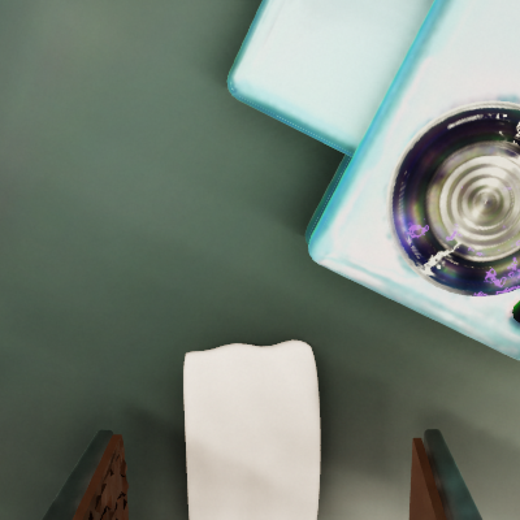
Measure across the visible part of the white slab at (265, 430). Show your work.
Actual size: about 3.4 cm
Opposite edges: (186, 433), (319, 429)
Size in pixels = sqrt((319 - 186)^2 + (433 - 429)^2) = 133 px
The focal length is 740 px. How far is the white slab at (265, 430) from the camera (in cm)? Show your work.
Distance = focal length * actual size / size in pixels = 740 * 3.4 / 133 = 18.9 cm
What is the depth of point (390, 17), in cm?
14.6
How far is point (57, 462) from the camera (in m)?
0.197
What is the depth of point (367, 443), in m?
0.195
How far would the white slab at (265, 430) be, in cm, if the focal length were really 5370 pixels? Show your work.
Distance = focal length * actual size / size in pixels = 5370 * 3.4 / 133 = 137.3 cm
